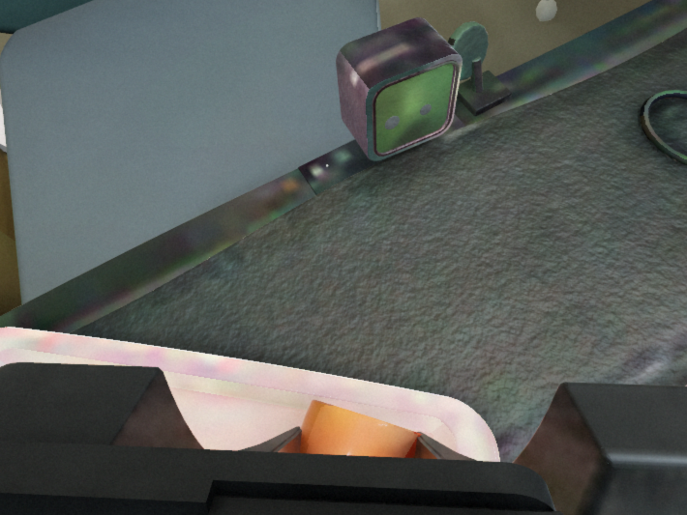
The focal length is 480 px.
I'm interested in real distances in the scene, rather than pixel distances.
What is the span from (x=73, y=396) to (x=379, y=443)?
0.106 meters

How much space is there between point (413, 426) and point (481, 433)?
1.01 inches

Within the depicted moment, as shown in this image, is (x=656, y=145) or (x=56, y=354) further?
(x=656, y=145)

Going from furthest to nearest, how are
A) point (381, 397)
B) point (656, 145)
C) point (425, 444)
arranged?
1. point (656, 145)
2. point (381, 397)
3. point (425, 444)

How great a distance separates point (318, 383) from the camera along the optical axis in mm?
187

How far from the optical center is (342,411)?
143mm

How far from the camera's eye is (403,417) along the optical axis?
184mm

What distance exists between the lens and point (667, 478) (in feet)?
0.143

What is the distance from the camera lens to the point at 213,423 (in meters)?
0.191

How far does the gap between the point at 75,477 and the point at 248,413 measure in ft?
0.523

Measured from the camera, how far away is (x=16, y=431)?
45 millimetres

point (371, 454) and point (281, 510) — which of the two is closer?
point (281, 510)

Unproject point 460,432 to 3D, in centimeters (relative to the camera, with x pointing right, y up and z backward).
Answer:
(4.3, -6.5, -17.8)

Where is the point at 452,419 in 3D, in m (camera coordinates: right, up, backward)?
(0.041, -0.061, -0.180)

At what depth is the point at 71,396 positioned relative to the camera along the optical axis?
49 mm

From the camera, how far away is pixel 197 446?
0.066m
